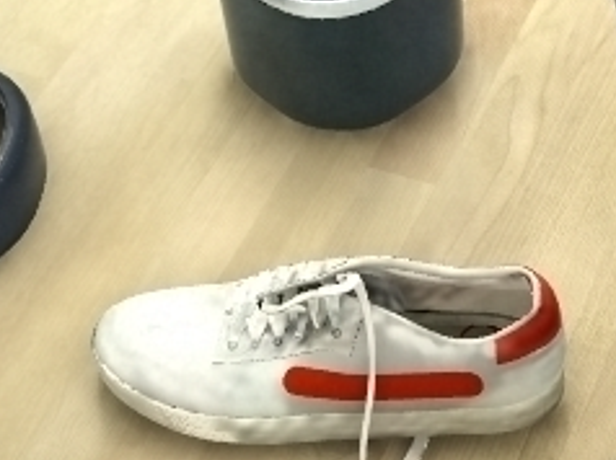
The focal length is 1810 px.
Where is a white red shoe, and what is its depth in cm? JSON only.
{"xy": [490, 363], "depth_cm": 86.6}
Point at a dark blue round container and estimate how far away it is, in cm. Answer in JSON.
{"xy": [330, 29], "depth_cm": 99.2}
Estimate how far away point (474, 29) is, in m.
1.11
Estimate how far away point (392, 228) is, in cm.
100.1
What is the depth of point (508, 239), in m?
0.99
